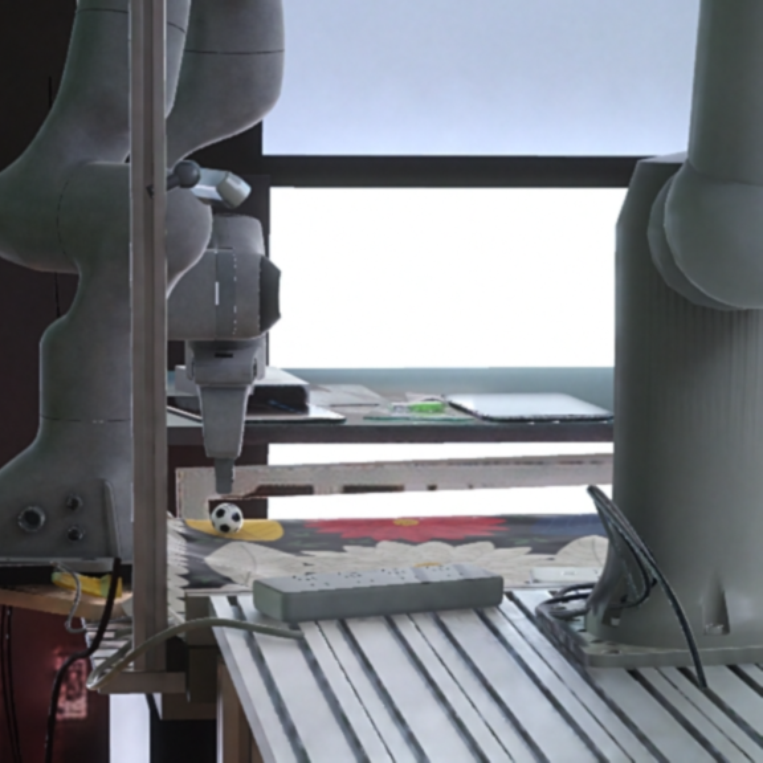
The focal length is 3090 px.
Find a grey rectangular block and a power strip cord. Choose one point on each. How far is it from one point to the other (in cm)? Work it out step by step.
Grey rectangular block: at (383, 595), depth ≈ 254.7 cm
Power strip cord: at (190, 624), depth ≈ 251.5 cm
Gap in the image plane ≈ 16.0 cm
Depth gap = 254.7 − 251.5 = 3.2 cm
Straight-line distance = √(gap in the image plane² + depth gap²) = √(16.0² + 3.2²) = 16.3 cm
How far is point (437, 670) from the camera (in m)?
2.343
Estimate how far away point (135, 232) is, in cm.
264.3
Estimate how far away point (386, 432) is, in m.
4.157
